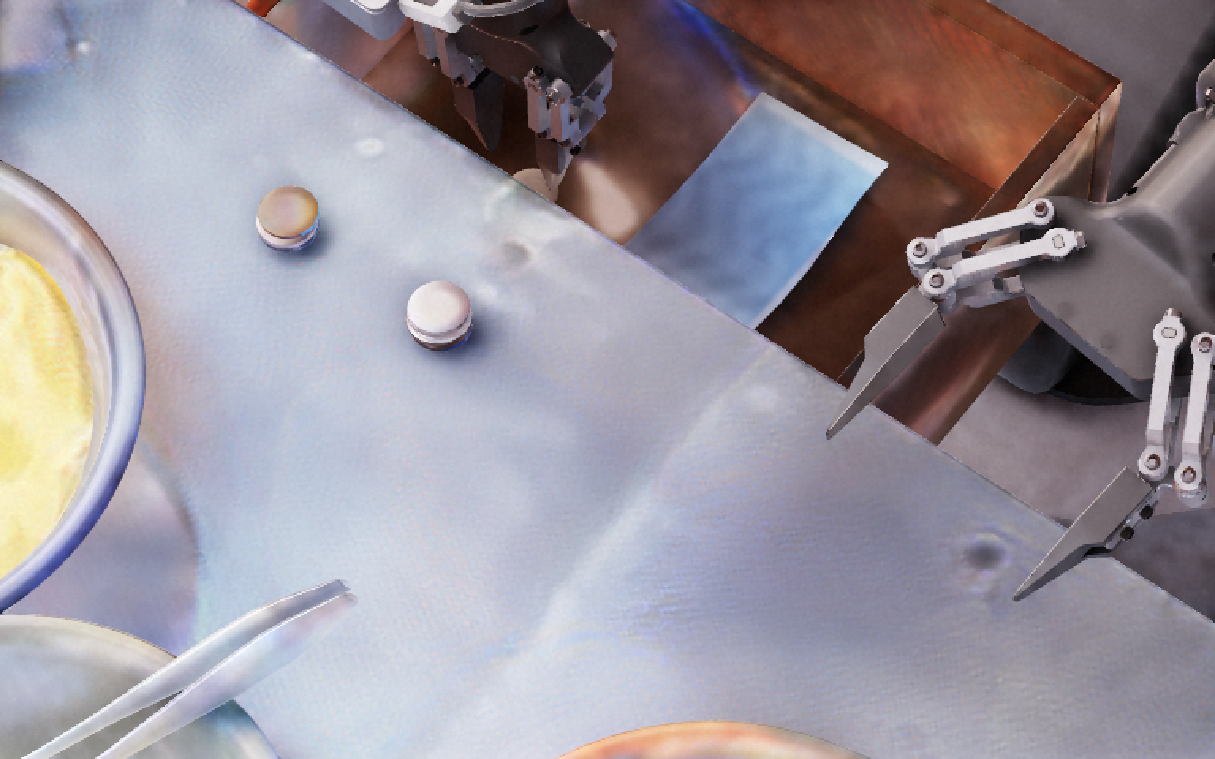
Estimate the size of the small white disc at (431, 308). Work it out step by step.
Physical size ≈ 2.4 cm
Edge pixels: (408, 308), (469, 308)
Size in pixels = 469 - 408 = 61 px
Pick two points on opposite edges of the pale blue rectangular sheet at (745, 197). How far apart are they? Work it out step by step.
Physical size ≈ 7.1 cm
Edge pixels: (701, 164), (820, 254)
Size in pixels = sqrt((820 - 701)^2 + (254 - 164)^2) = 149 px
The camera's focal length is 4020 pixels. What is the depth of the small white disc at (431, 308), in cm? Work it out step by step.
Depth = focal length * physical size / size in pixels = 4020 * 2.4 / 61 = 158.2 cm
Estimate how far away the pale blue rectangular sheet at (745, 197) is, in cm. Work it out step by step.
Depth = focal length * physical size / size in pixels = 4020 * 7.1 / 149 = 191.6 cm
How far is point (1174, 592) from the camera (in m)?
2.04
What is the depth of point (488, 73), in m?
1.78
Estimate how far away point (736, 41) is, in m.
1.89
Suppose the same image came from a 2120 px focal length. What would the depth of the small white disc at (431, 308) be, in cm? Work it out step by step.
Depth = focal length * physical size / size in pixels = 2120 * 2.4 / 61 = 83.4 cm
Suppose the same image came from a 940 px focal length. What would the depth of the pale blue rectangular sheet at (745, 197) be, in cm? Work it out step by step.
Depth = focal length * physical size / size in pixels = 940 * 7.1 / 149 = 44.8 cm
